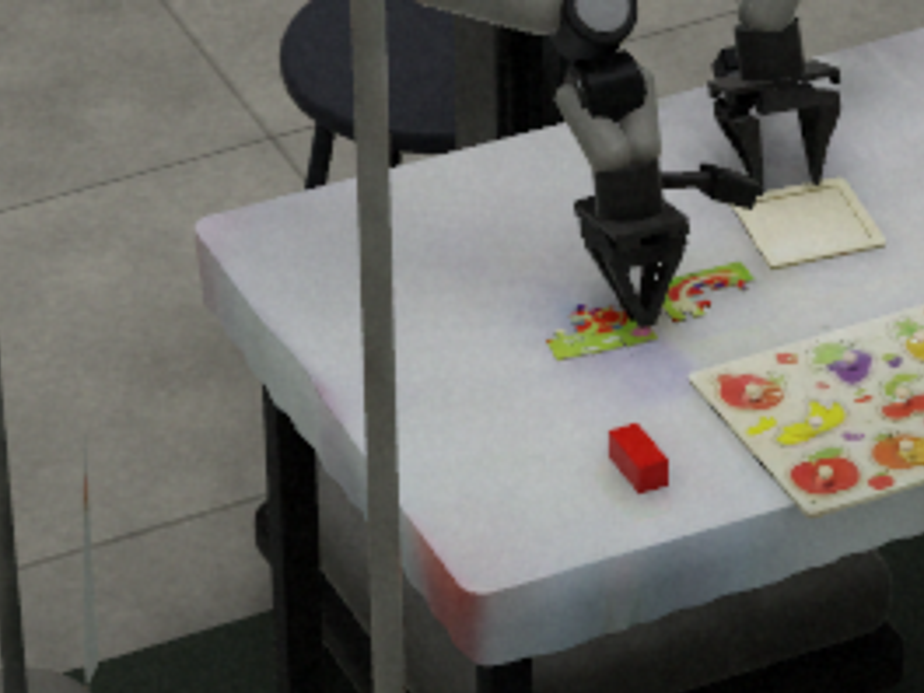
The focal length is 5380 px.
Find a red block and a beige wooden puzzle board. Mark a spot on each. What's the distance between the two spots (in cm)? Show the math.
Red block: pixel (628, 453), depth ≈ 431.6 cm
Beige wooden puzzle board: pixel (817, 211), depth ≈ 462.4 cm
Difference in the image plane ≈ 27.1 cm
Depth difference = 462.4 - 431.6 = 30.8 cm
Distance = √(difference in the image plane² + depth difference²) = √(27.1² + 30.8²) = 41.0 cm
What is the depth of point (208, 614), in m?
5.38
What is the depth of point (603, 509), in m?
4.30
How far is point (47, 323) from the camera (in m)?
5.78
